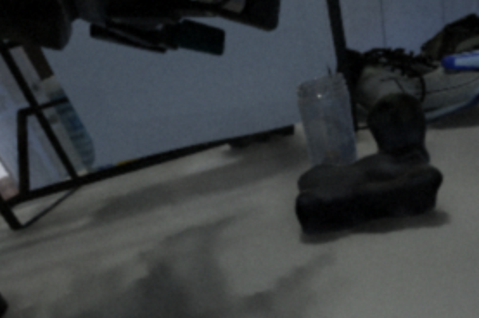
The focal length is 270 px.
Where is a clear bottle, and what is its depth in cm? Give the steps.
Position in the image: (331, 90)
Edges: (302, 124), (352, 117)
Size in the image = √((352 - 302)² + (124 - 117)²) = 50 px
Real size ≈ 4.5 cm
Depth = focal length · real size / size in the image = 270 · 4.5 / 50 = 24.3 cm
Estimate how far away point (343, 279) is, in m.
0.17
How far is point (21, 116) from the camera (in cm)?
46.6
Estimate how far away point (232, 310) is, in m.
0.17
